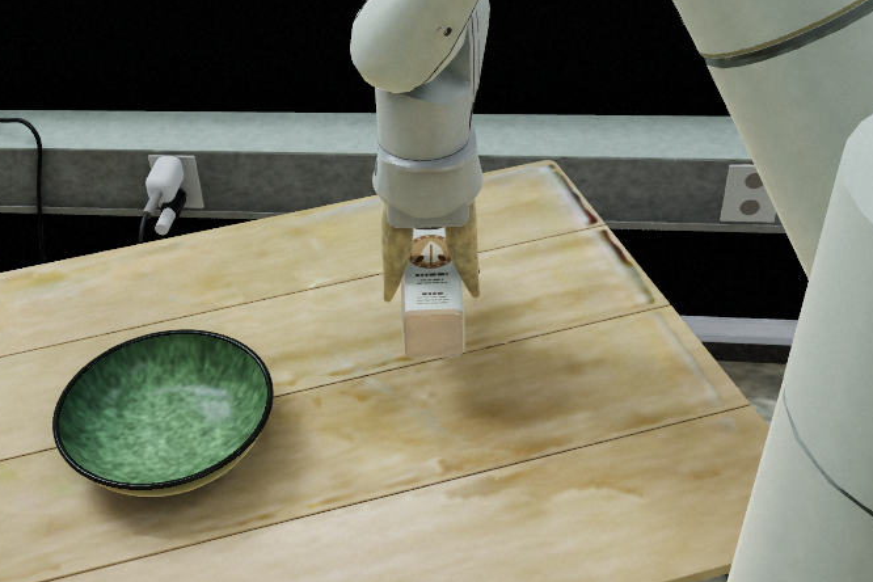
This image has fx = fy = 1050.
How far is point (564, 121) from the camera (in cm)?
145.0
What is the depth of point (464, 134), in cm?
88.3
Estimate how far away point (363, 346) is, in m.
1.070
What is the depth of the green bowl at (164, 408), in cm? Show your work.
Physical size ≈ 20.0 cm
Edges: (57, 449), (271, 378)
Size in the image = √((271 - 57)² + (449 - 378)²) = 225 px
Distance from the camera = focal length × physical size / size in the image = 1050 × 20.0 / 225 = 93.3 cm
